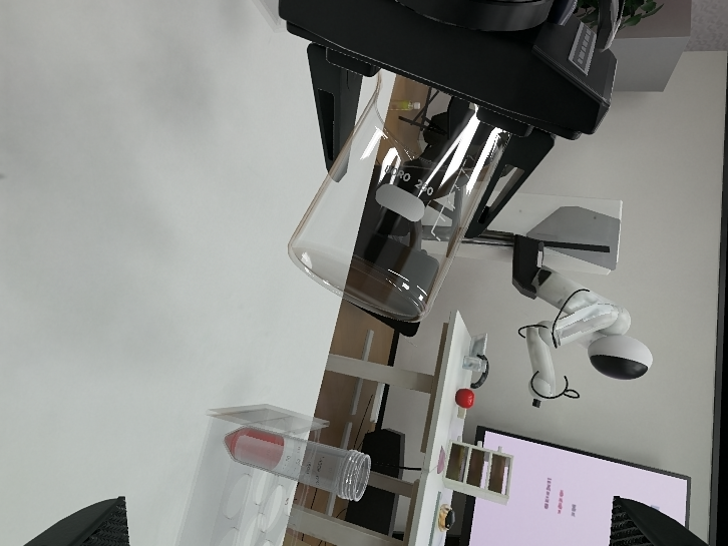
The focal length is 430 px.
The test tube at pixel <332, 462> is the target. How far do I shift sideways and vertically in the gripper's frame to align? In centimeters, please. 3.2 left; 11.1 down
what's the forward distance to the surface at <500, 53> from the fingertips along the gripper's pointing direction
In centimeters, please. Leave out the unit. 6.2
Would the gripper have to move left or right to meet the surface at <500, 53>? right
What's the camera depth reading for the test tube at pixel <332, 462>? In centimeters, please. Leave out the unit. 28.9
